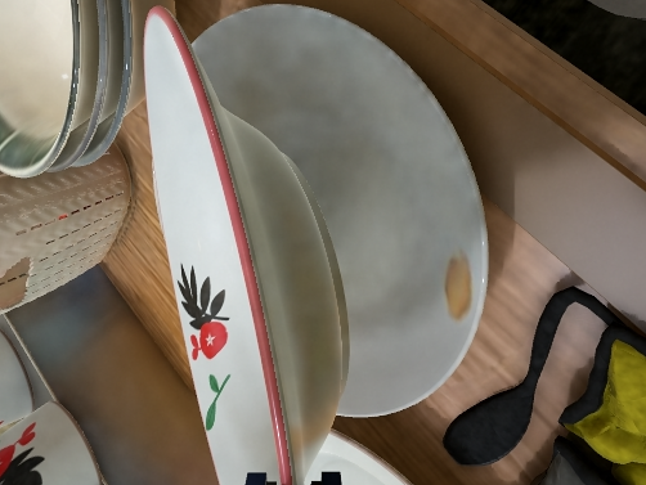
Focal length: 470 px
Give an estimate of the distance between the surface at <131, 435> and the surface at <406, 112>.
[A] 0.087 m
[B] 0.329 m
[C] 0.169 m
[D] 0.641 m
[B]
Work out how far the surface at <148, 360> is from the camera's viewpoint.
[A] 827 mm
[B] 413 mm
[B]
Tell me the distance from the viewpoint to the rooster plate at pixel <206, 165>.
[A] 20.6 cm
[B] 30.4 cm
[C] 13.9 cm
[A]
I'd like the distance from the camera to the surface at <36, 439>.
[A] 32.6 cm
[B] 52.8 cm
[A]
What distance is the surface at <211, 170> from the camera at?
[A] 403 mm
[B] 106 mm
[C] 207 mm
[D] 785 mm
[C]
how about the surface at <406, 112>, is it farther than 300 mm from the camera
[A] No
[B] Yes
[A]
